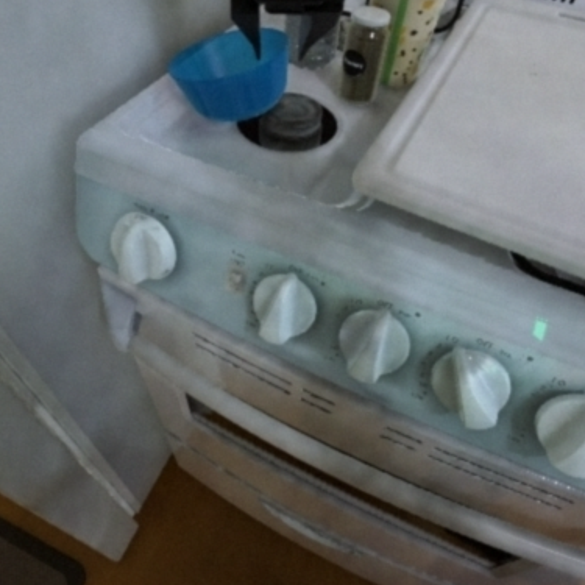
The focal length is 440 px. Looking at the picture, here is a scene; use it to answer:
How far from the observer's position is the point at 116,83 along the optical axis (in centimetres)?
42.5

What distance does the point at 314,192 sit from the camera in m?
0.372

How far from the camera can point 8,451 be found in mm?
501

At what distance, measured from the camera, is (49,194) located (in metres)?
0.409

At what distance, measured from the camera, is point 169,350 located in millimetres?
526

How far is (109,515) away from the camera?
2.785ft

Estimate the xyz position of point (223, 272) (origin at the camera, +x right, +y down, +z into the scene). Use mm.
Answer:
(-57, -25, 366)

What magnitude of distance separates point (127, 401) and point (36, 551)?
0.510 meters

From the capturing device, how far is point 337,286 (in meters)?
0.335

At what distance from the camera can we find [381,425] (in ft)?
1.352

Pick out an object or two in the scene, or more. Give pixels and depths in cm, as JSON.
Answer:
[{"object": "knob", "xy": [141, 261], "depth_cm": 36.0}, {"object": "broiler drawer", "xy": [406, 581], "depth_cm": 83.2}, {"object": "blue bowl", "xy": [251, 88], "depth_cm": 36.6}]

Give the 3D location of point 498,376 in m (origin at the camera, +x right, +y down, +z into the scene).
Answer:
(0.136, 0.048, 0.309)
